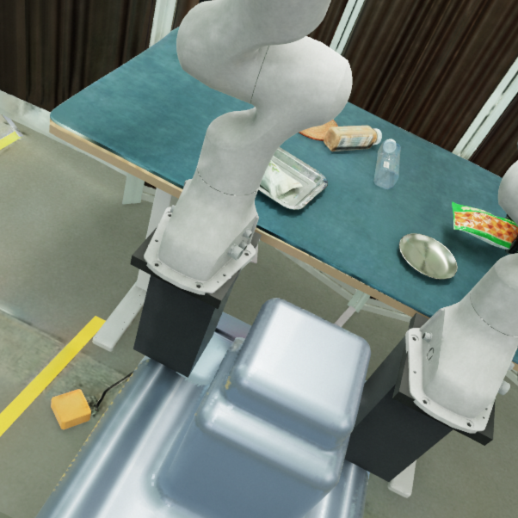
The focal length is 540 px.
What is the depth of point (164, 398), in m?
1.19
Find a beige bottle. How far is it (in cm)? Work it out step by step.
Position in the image: (332, 138)
Endpoints: (323, 139), (376, 137)
Span in pixels = sqrt((376 - 323)^2 + (139 - 137)^2) = 53 px
Real span: about 14.2 cm
Distance = focal length * real span / span in pixels = 540 * 14.2 / 53 = 144.7 cm
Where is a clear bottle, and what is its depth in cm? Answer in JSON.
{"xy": [384, 157], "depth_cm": 132.4}
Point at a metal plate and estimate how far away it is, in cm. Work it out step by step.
Position in the image: (428, 260)
Endpoints: (399, 242), (456, 270)
Span in pixels = sqrt((456 - 399)^2 + (270 - 242)^2) = 64 px
Real span: about 13.7 cm
Distance = focal length * real span / span in pixels = 540 * 13.7 / 64 = 115.6 cm
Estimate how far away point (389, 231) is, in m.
1.22
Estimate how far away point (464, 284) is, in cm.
117.0
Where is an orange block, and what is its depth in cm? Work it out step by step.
Position in the image: (80, 408)
Endpoints: (55, 414), (97, 399)
Span in pixels = sqrt((97 - 55)^2 + (414 - 399)^2) = 45 px
Real span: about 11.8 cm
Distance = focal length * real span / span in pixels = 540 * 11.8 / 45 = 141.6 cm
